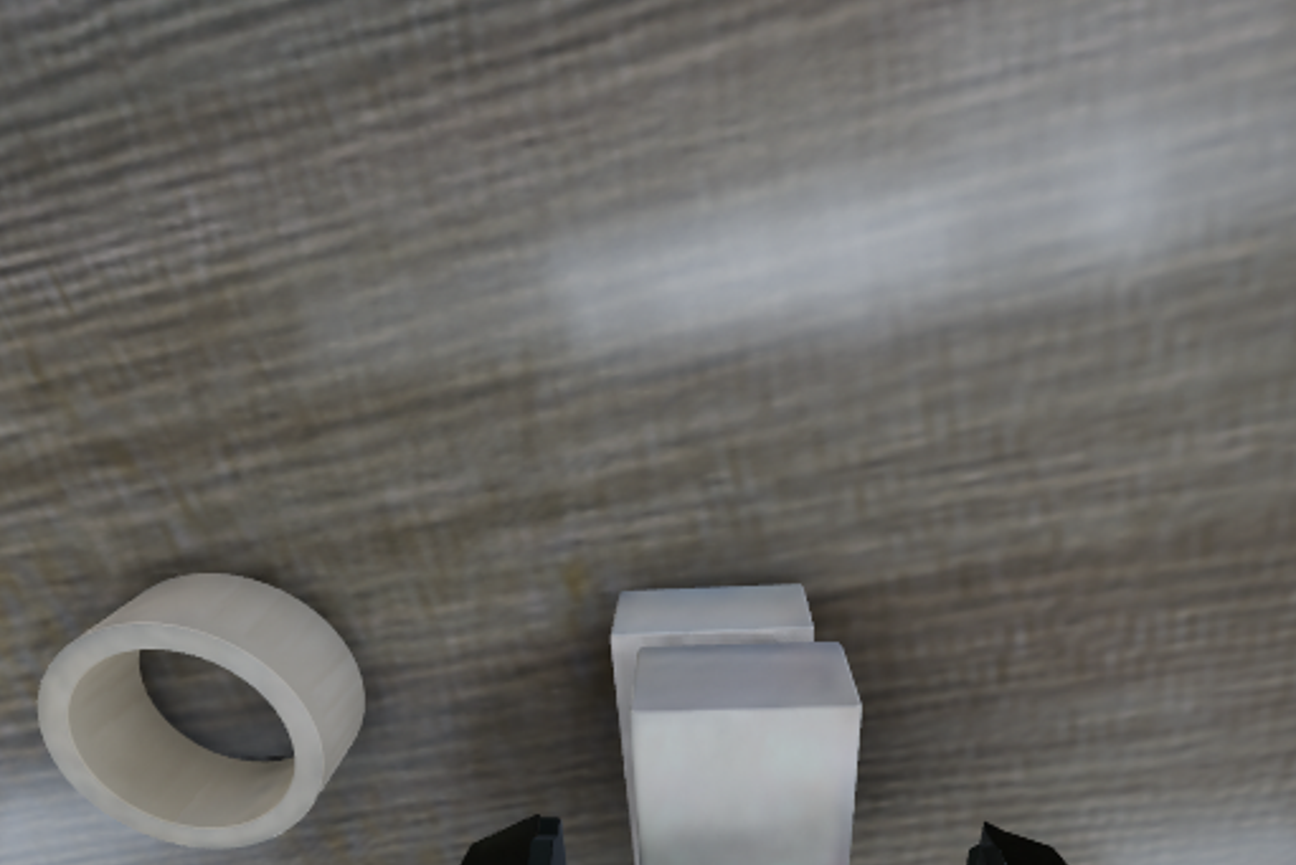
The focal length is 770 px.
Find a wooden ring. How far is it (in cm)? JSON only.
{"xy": [287, 655], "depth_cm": 11.2}
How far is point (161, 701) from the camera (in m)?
0.130
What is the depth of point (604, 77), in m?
0.093
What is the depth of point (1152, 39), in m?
0.091
